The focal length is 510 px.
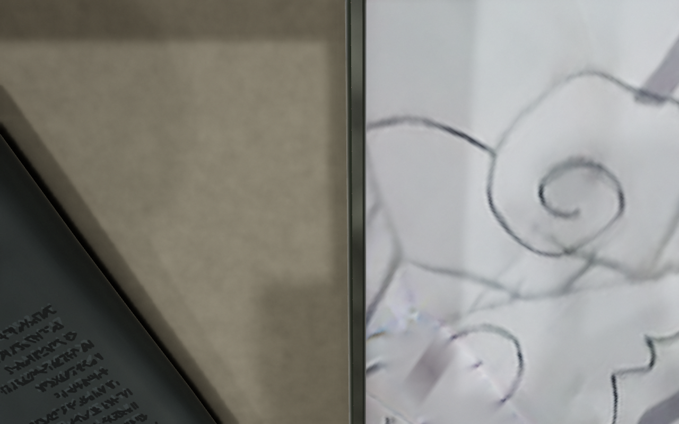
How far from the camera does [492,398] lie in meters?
0.134

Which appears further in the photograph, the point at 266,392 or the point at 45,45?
the point at 266,392

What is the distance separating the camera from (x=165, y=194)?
0.382 feet

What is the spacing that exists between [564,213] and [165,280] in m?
0.097

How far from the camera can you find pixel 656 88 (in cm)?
11.3

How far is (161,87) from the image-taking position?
110mm

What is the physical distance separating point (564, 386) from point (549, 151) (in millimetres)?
63

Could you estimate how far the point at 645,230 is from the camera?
12.1 centimetres

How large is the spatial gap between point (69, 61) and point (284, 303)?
72 mm

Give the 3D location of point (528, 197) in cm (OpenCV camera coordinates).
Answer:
(4.5, -0.3, 11.9)

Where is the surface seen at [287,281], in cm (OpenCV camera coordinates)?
(-1.3, 1.7, 12.2)

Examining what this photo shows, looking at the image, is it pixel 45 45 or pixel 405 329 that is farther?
pixel 405 329

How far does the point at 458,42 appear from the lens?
11.0cm

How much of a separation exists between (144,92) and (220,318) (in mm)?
56

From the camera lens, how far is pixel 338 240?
0.391 feet

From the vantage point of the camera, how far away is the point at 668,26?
109 mm

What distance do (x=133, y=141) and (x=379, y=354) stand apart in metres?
0.079

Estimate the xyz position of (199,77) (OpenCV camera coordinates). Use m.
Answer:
(-0.030, -0.029, 0.110)

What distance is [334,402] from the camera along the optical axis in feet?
0.429
